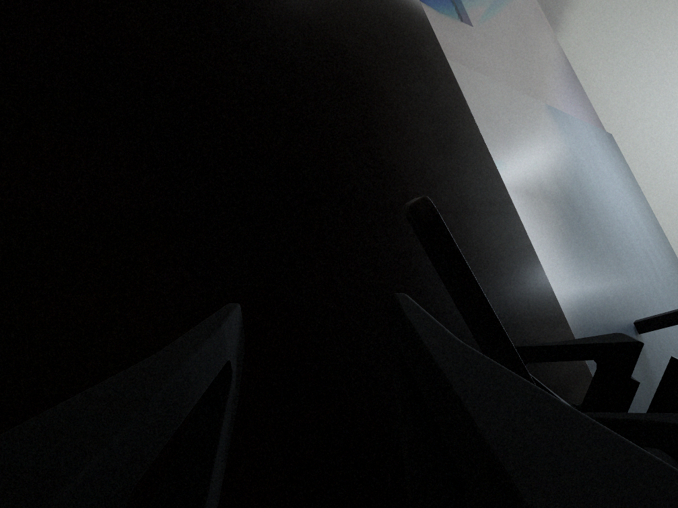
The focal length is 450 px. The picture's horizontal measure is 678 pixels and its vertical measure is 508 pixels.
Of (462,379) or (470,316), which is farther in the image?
(470,316)

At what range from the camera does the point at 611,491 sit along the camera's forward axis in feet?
0.137

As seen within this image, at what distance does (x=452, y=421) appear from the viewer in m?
0.062

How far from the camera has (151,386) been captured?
0.226 feet

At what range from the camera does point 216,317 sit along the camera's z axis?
0.102 metres

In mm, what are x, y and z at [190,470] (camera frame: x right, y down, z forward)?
(-31, 45, 93)

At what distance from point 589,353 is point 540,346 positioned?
0.028m

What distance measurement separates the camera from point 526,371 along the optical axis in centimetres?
18.2

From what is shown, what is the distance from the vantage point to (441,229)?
0.590ft

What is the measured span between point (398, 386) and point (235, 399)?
3.9 cm

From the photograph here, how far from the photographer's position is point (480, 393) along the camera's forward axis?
0.061 m

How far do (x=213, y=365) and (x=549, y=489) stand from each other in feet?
0.220

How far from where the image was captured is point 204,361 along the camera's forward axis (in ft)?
0.284

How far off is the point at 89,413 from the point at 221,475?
4.8 centimetres

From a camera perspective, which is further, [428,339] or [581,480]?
[428,339]

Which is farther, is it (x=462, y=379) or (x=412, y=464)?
(x=412, y=464)

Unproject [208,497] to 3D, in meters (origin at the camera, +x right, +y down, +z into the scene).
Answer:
(-0.026, 0.049, 0.091)
